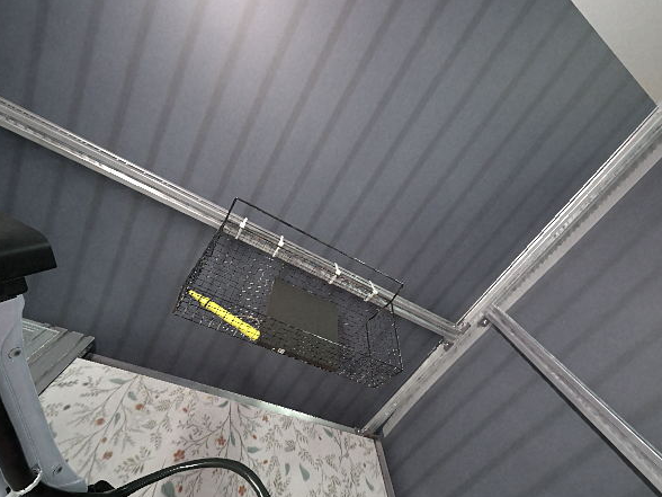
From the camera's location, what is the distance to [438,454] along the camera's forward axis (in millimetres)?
588

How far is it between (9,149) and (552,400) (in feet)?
3.186

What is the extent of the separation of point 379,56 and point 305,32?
0.115m

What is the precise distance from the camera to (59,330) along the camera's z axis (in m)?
0.523

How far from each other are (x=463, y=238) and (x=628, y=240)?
0.262m

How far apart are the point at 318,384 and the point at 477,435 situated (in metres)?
0.361

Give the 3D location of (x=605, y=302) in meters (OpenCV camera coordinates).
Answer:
(0.468, 0.093, 0.457)

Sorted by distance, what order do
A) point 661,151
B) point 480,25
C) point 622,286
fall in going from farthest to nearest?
point 661,151, point 622,286, point 480,25

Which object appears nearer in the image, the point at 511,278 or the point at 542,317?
the point at 542,317

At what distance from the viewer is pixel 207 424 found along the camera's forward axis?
1.715ft

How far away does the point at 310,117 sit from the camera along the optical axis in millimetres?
427

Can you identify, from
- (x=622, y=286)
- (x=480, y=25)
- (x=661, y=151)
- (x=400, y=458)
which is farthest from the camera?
(x=400, y=458)

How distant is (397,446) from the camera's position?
0.693m

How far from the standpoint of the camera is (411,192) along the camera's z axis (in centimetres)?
49.6

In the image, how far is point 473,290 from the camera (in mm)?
609

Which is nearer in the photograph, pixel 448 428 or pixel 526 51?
pixel 526 51

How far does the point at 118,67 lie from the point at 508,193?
2.238 ft

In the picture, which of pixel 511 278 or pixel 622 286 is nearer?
pixel 622 286

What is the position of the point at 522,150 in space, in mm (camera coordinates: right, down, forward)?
(349, -178, 487)

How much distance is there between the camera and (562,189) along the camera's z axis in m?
0.529

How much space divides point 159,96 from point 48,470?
1.452 ft

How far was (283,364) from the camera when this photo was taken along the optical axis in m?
0.641

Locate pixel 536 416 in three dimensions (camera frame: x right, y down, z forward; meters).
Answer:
(0.360, 0.295, 0.468)
